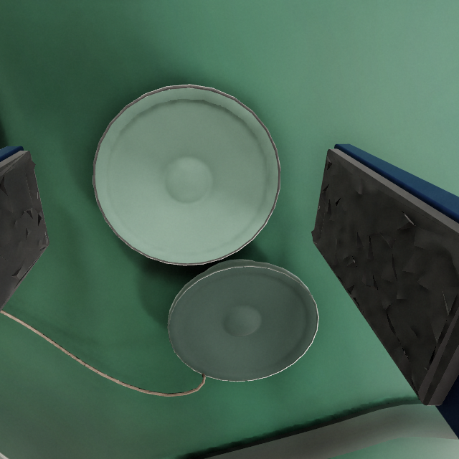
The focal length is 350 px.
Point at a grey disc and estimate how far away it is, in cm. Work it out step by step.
Pixel: (156, 177)
Edge pixels: (116, 115), (256, 235)
Apparent size = √((256 - 116)² + (235 - 115)²) = 184 px
Physical size ≈ 5.1 cm
Depth = focal length · physical size / apparent size = 350 · 5.1 / 184 = 9.7 cm
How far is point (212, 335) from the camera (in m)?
0.124
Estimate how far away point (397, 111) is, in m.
0.108
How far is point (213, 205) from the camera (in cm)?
10.2
